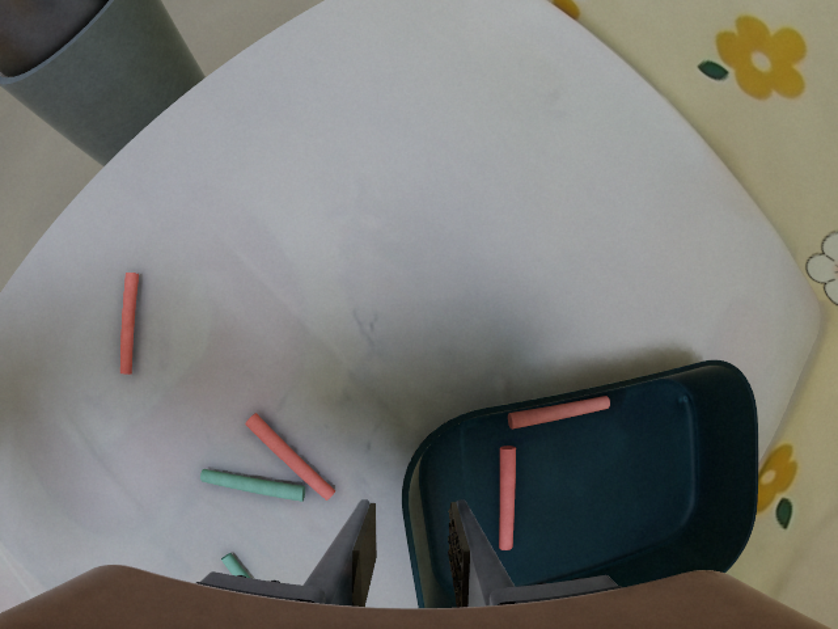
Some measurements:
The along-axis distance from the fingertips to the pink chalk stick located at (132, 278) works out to 9 centimeters.
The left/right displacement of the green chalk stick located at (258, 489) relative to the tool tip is 10 centimeters left.
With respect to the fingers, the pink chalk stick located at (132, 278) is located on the left.
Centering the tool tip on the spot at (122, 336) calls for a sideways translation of 21 centimeters left.
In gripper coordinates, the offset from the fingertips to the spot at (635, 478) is 16 centimeters right, 2 centimeters down and 12 centimeters forward.
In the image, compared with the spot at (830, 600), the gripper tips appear higher.
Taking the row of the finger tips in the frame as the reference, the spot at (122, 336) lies above it.
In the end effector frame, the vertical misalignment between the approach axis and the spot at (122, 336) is 8 centimeters up.
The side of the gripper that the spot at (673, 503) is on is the right.
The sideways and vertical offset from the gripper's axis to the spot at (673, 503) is 20 centimeters right and 5 centimeters down.
